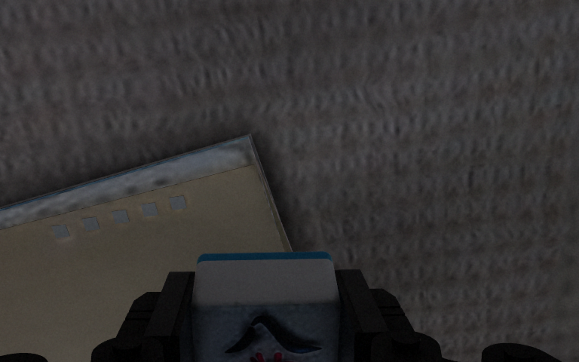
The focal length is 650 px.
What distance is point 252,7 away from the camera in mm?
179

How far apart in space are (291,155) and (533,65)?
2.97 inches

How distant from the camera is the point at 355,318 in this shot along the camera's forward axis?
5.02 inches

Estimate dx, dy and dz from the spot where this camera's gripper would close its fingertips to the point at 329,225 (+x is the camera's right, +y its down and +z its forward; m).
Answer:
(0.019, -0.018, 0.061)

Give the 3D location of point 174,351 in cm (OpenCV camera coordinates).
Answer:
(-2.1, 3.2, 12.1)

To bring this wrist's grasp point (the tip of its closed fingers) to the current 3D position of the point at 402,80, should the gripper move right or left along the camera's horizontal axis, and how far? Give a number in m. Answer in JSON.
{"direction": "right", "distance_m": 0.038}

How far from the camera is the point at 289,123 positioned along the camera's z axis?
0.195 meters

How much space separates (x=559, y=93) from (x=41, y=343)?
186mm

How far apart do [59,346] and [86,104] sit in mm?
87

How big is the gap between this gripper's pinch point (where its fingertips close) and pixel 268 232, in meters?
0.051

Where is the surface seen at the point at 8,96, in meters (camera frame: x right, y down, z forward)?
(-0.082, -0.025, 0.190)

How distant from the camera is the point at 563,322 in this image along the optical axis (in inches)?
9.24

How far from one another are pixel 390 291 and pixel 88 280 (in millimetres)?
102

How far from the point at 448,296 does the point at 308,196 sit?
0.065 meters

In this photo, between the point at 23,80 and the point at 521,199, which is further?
the point at 521,199

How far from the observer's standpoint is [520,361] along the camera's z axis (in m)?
0.107

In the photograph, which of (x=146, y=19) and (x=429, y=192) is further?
(x=429, y=192)

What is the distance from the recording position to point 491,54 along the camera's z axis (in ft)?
0.609

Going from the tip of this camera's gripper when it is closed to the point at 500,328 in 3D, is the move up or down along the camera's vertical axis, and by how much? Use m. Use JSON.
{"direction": "down", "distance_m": 0.021}

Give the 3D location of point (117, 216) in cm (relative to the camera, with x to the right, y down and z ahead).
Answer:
(-5.2, 1.1, 19.7)

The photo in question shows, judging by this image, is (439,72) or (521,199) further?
(521,199)

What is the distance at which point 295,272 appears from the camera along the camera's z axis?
0.147 metres

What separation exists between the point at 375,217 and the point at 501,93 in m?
0.055

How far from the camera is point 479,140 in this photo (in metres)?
0.199

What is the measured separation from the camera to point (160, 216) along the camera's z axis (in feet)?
0.649
